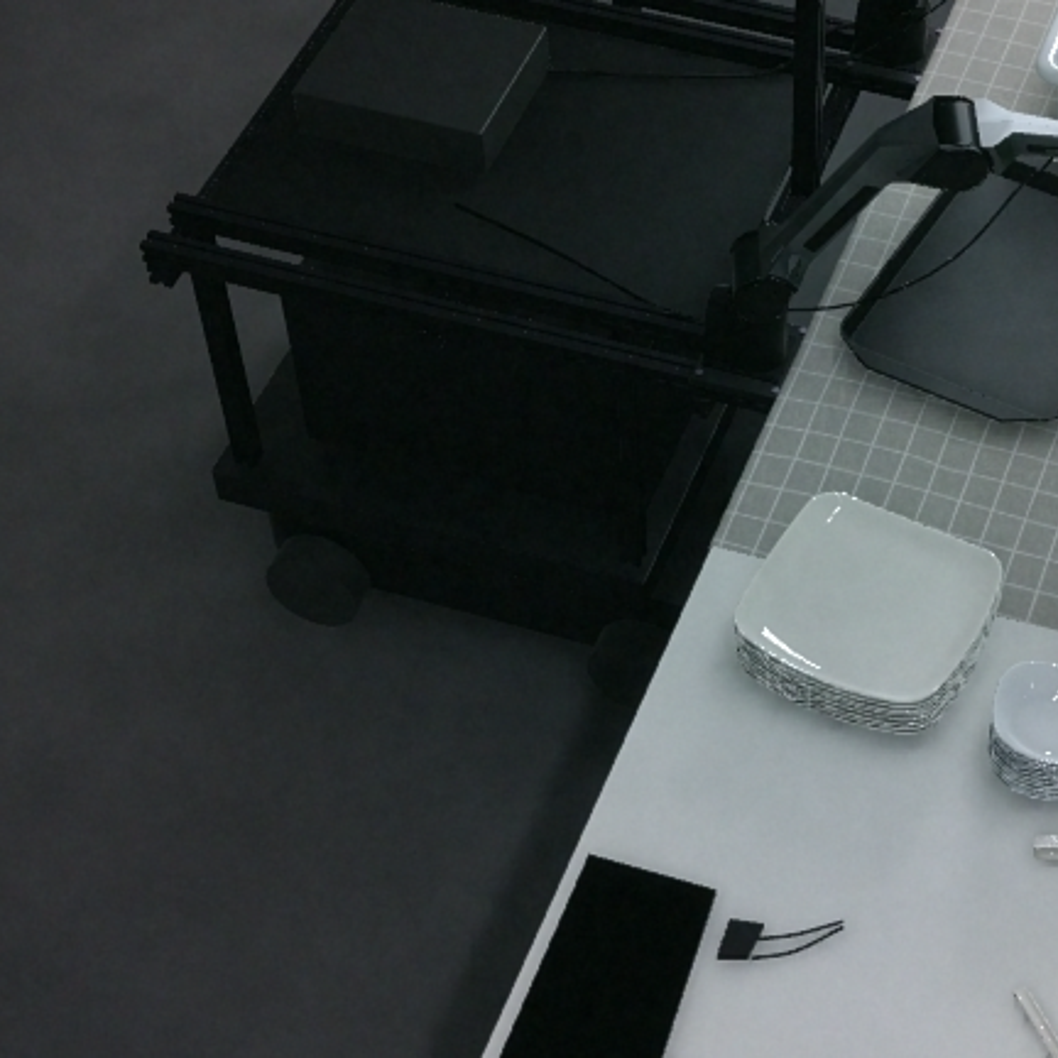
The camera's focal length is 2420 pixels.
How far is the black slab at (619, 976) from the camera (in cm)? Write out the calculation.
Physical span ≈ 13.9 cm
Edges: (545, 952), (682, 997)
Apparent span = √((682 − 545)² + (997 − 952)²) = 144 px
Distance from the camera = focal length × physical span / apparent span = 2420 × 13.9 / 144 = 233.6 cm
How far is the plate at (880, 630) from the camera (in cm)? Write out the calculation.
Physical span ≈ 23.7 cm
Edges: (764, 559), (972, 642)
Apparent span = √((972 − 764)² + (642 − 559)²) = 224 px
Distance from the camera = focal length × physical span / apparent span = 2420 × 23.7 / 224 = 256.0 cm
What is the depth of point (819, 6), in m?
2.85
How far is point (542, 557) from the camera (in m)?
3.28
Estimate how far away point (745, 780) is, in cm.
244.9
